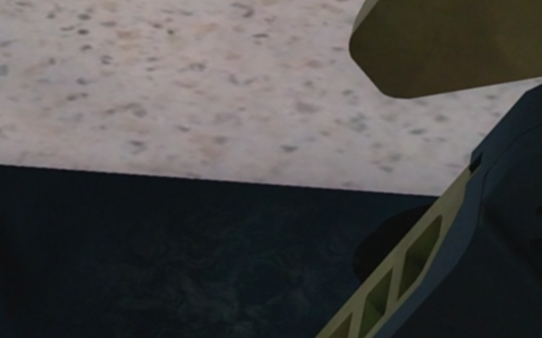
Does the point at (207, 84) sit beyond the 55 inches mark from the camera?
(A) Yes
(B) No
(B) No
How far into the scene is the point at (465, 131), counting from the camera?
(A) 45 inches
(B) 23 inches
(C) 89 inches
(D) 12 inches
(B) 23 inches
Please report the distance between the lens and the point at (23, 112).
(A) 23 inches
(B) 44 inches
(A) 23 inches
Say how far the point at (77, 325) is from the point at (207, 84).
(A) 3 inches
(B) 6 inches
(A) 3 inches
